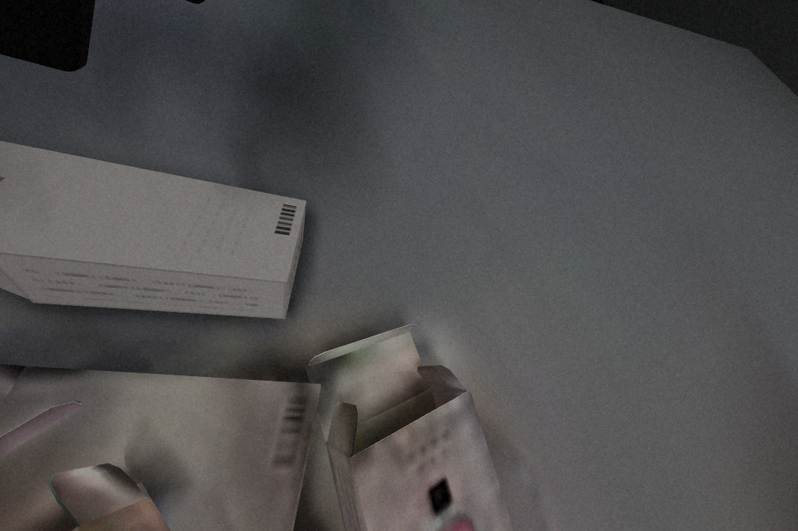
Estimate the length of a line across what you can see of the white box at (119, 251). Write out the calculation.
Physical span ≈ 5.4 cm
Edge pixels: (109, 308), (136, 167)
Apparent span = sqrt((136 - 109)^2 + (308 - 167)^2) = 144 px
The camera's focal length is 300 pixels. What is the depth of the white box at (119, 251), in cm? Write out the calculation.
Distance = focal length * physical span / apparent span = 300 * 5.4 / 144 = 11.2 cm
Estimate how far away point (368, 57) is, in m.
0.255
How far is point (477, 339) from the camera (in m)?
0.177
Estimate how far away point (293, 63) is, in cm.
21.8
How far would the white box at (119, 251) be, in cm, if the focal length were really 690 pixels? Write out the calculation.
Distance = focal length * physical span / apparent span = 690 * 5.4 / 144 = 25.9 cm
